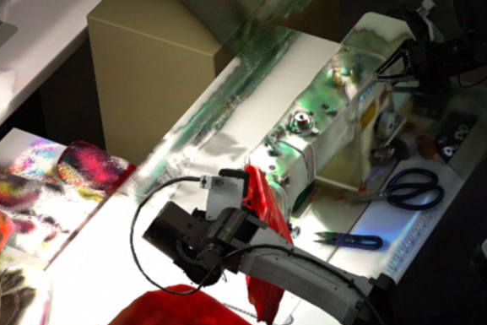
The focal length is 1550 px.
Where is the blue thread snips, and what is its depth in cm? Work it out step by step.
Location: (354, 237)
Edge pixels: (324, 238), (383, 243)
Size in pixels = sqrt((383 - 324)^2 + (243 - 238)^2) = 59 px
True size: about 11.0 cm
Depth = focal length * true size / size in pixels = 1550 * 11.0 / 59 = 289.0 cm
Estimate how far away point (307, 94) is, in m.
2.84
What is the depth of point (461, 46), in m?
2.43
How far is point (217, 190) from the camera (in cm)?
228.0
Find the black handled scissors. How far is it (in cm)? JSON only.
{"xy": [376, 196], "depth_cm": 295.7}
